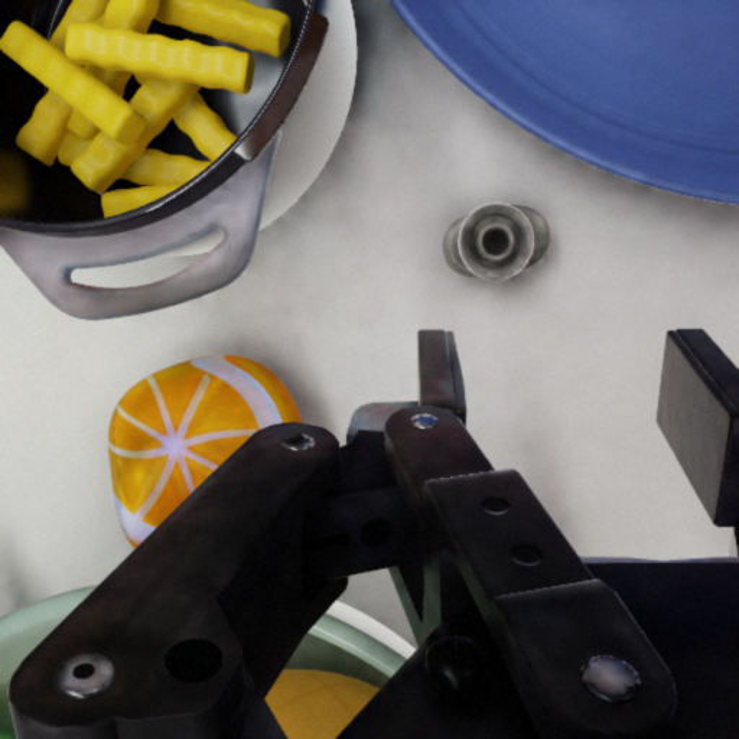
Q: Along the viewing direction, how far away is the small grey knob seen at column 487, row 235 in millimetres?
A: It's roughly 235 mm from the lens.
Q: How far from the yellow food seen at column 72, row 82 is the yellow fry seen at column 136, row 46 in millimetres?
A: Approximately 21 mm.
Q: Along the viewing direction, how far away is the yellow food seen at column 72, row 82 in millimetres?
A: That's 228 mm.
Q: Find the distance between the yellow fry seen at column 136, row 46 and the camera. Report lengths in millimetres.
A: 223 mm, roughly.
